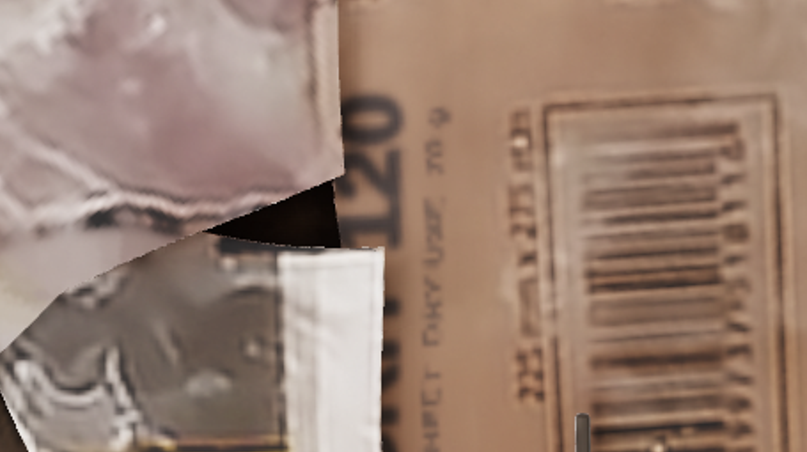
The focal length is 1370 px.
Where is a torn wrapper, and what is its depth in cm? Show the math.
Position in the image: (172, 376)
Opposite edges: (9, 408), (381, 405)
Span in pixels = sqrt((381 - 9)^2 + (408 - 405)^2) = 372 px
Actual span: about 6.4 cm
Depth = focal length * actual span / span in pixels = 1370 * 6.4 / 372 = 23.6 cm
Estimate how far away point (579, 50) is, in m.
0.229
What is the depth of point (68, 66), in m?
0.221
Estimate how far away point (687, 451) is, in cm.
23.9
